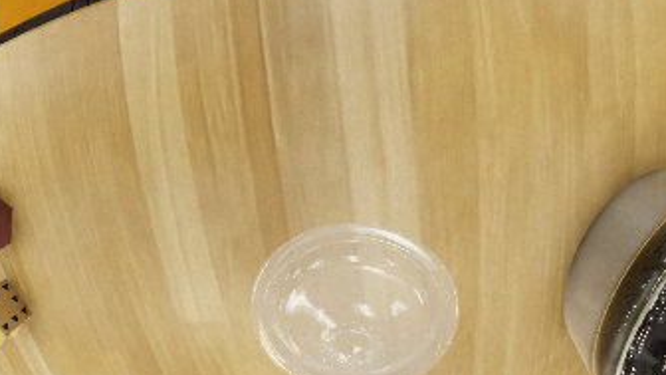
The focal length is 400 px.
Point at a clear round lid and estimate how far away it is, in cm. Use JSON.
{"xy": [306, 300], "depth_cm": 15.7}
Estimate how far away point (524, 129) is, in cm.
15.6
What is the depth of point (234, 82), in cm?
14.9
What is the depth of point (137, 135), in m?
0.154
